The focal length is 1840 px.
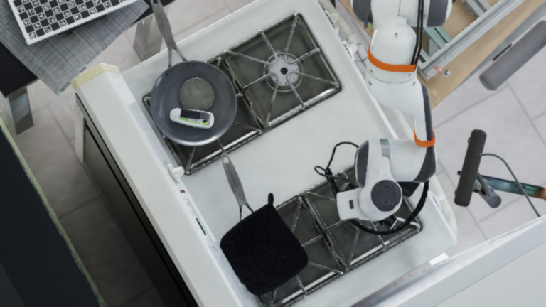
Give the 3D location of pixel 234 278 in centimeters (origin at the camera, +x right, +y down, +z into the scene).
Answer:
(-8.9, 28.6, 422.7)

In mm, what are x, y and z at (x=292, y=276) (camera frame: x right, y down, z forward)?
(45, 284, 4268)

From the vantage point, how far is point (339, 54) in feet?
14.77

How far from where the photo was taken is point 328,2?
4.66 m

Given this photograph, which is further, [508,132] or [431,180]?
[508,132]

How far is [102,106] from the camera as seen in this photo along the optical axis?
4.16 metres

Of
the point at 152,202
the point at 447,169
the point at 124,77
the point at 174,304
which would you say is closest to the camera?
the point at 152,202

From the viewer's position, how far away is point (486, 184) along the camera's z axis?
13.347 ft

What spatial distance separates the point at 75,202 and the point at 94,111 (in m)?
1.18

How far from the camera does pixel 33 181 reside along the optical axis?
17.050ft

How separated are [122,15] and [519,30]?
39.69 inches

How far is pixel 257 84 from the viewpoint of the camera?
4502mm

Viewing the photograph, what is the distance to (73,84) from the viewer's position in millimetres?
4171

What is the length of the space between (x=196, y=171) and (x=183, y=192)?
220mm

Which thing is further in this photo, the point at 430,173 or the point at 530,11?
the point at 530,11

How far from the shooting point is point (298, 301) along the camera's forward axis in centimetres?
441.9

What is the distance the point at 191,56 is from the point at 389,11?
0.69 meters
